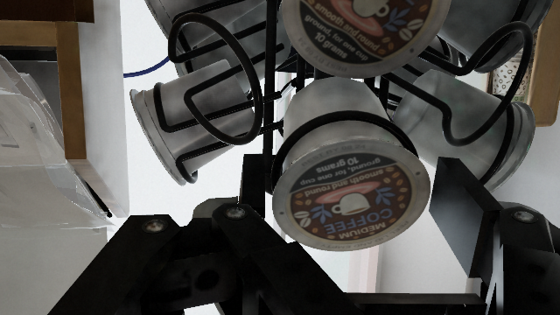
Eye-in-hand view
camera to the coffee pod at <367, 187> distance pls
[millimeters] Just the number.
158
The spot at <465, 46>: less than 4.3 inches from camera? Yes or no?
No
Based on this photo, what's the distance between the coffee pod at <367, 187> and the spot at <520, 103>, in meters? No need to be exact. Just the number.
0.12
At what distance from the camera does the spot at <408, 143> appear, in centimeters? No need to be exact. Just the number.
16
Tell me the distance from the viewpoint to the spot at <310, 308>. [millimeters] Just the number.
86
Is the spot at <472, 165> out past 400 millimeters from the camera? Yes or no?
No
